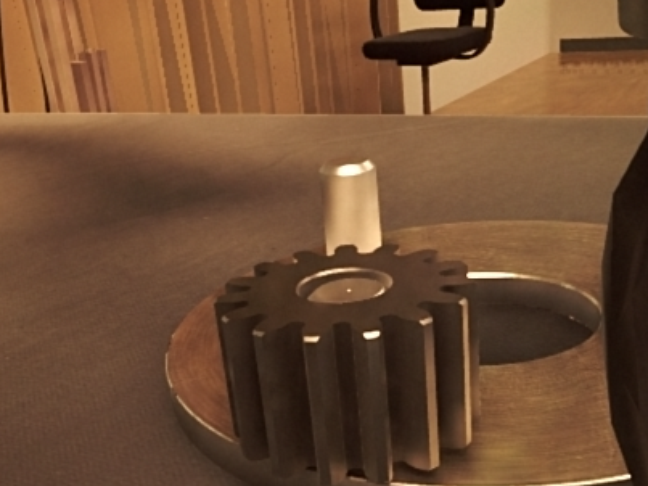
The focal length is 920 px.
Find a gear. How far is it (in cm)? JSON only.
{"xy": [325, 407], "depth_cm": 13.6}
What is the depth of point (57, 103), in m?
1.20
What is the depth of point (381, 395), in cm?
13.5
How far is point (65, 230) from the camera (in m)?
0.33
